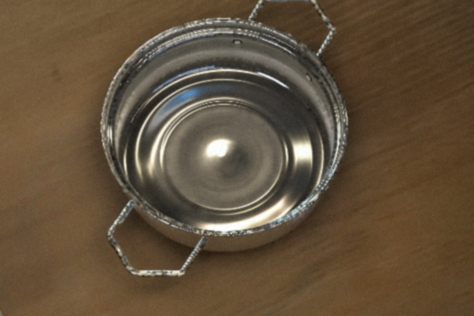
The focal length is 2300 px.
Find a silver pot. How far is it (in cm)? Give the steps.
Location: (192, 156)
Opposite edges: (112, 174), (342, 94)
Size in the image = sqrt((342 - 112)**2 + (174 - 94)**2) = 244 px
Physical size ~ 9.9 cm
Depth = focal length * physical size / size in the image = 2300 * 9.9 / 244 = 93.3 cm
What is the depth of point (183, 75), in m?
0.970
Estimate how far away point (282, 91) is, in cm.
96.7
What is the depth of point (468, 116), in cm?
96.2
